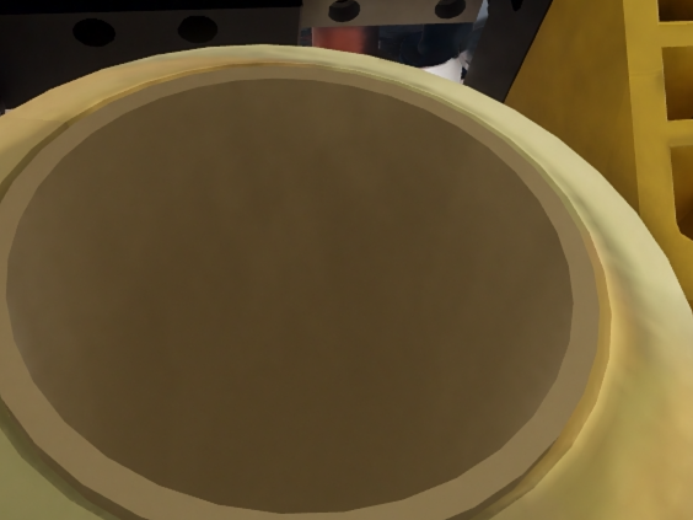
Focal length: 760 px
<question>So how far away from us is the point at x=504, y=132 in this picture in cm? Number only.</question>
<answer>7.1</answer>
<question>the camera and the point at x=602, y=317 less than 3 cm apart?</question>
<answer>no</answer>
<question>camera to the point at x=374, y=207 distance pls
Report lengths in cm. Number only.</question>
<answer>8.2</answer>
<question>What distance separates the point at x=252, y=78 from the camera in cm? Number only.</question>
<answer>7.1</answer>
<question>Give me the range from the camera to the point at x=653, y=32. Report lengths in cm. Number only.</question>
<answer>8.0</answer>
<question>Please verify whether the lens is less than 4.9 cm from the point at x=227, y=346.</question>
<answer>no</answer>
